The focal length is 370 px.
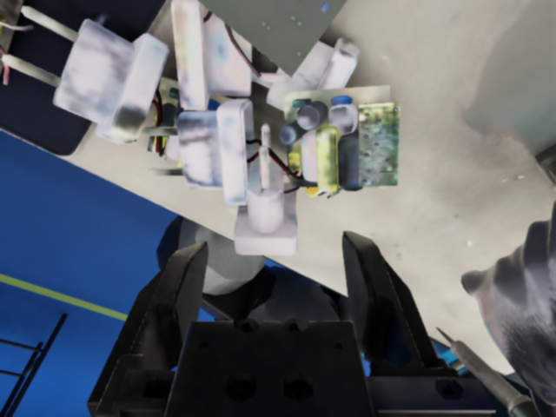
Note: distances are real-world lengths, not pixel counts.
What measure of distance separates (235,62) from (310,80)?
0.04 meters

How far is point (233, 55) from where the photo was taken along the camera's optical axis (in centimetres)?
15.4

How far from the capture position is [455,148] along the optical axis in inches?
8.87

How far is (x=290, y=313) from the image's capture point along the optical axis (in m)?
0.38

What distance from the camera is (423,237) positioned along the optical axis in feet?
0.91

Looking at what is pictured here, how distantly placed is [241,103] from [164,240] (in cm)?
27.5

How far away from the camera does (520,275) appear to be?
142 millimetres

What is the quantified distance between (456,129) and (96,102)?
187 millimetres

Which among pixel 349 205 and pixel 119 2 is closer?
pixel 119 2

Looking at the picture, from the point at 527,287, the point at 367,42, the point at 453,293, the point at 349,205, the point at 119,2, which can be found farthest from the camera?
the point at 453,293

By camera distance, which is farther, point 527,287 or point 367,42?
point 367,42

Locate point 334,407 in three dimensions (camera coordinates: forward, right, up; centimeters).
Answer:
(6.2, 0.9, -3.3)

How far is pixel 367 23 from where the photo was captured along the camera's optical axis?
0.567 feet

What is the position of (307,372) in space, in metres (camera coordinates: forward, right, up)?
(0.068, 0.005, -0.030)

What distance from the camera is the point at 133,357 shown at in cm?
8.4

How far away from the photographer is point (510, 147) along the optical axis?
0.23 m

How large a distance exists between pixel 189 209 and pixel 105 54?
4.50 inches
